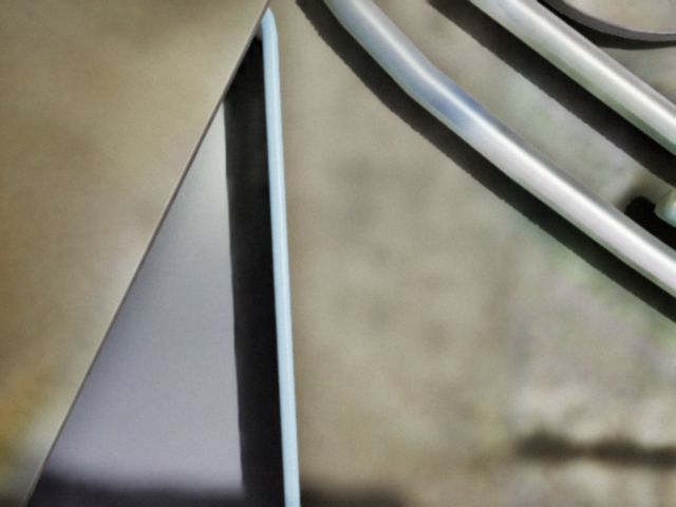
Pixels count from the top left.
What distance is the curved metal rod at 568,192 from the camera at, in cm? 10.8 cm.
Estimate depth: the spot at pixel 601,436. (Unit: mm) 117 mm.
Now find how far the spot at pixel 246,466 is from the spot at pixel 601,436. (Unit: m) 0.055 m.
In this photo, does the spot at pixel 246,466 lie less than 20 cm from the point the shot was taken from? Yes.
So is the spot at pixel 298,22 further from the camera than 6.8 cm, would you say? Yes.
